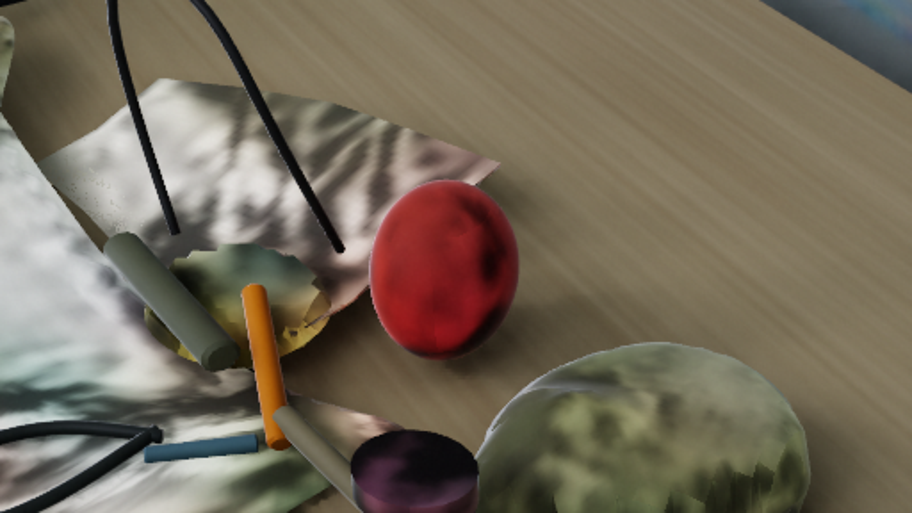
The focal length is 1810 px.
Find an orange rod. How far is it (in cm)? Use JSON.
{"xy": [276, 389], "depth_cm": 60.4}
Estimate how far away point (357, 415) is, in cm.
61.2
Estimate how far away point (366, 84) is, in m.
0.825
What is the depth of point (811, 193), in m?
0.734
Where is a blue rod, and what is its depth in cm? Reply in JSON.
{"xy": [223, 447], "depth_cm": 59.4}
